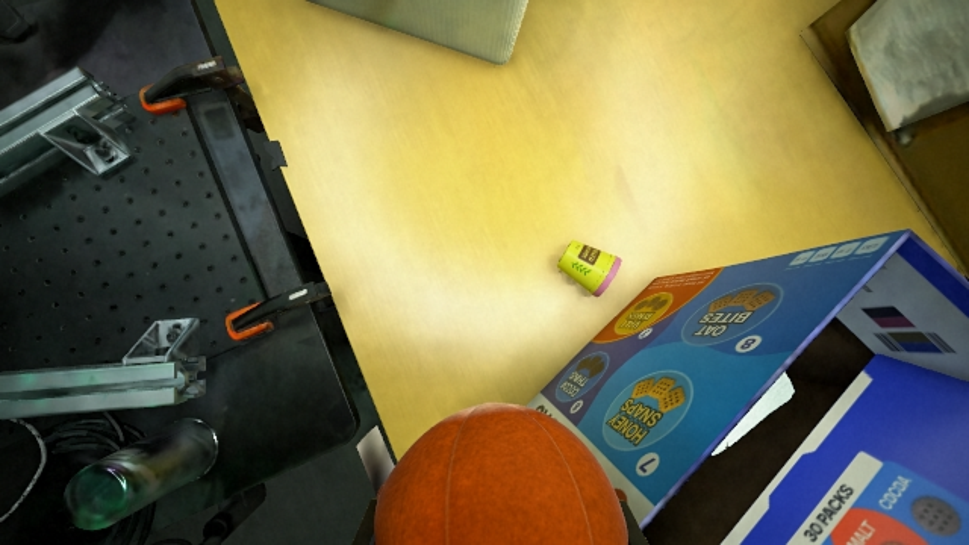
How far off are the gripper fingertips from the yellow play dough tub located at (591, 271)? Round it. 27 cm
